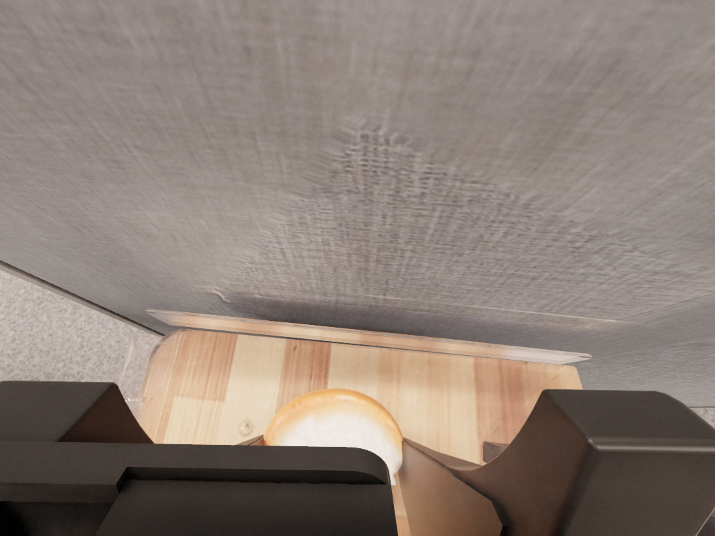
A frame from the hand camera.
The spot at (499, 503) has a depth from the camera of 2.6 inches.
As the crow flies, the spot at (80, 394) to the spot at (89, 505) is 0.6 inches.
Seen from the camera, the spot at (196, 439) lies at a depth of 7.7 inches.
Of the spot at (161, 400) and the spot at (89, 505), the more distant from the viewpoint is the spot at (161, 400).
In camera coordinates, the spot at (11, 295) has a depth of 30.9 inches.
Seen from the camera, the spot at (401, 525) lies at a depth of 7.5 inches.
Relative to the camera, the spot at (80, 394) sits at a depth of 1.8 inches.
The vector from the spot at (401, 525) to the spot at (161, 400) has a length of 6.1 inches.
